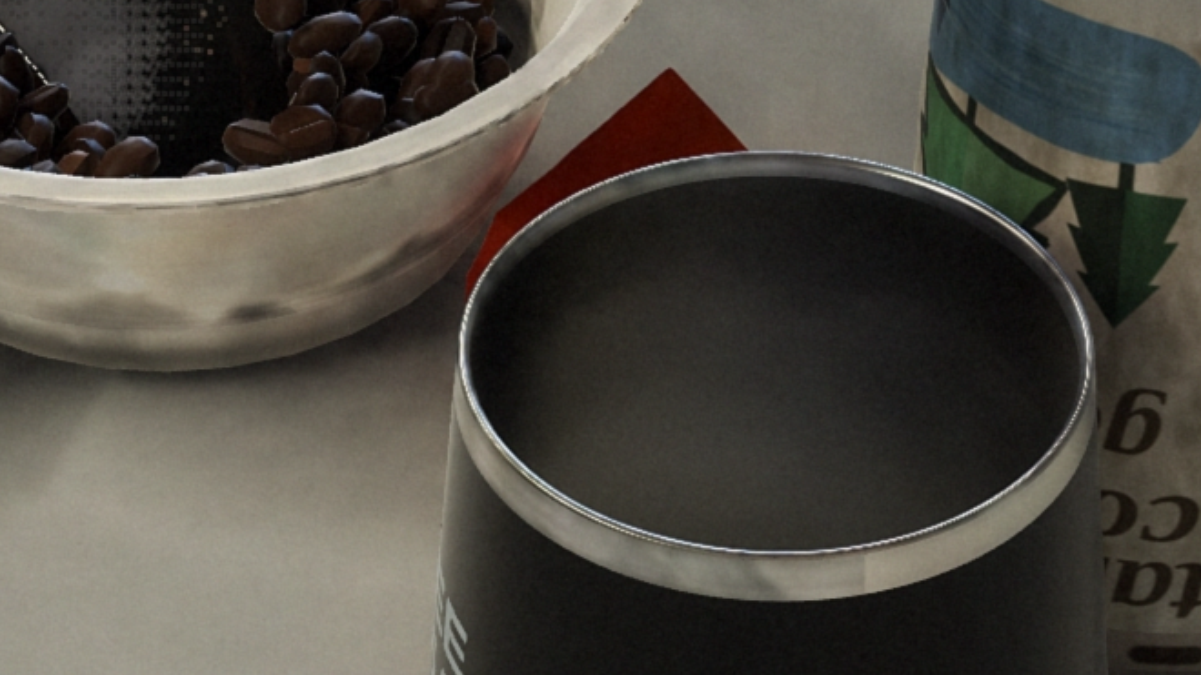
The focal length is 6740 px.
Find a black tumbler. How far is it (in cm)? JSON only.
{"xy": [857, 488], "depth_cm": 90.0}
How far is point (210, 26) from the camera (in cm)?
103.6
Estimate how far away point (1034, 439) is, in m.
0.867
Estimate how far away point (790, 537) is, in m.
0.910
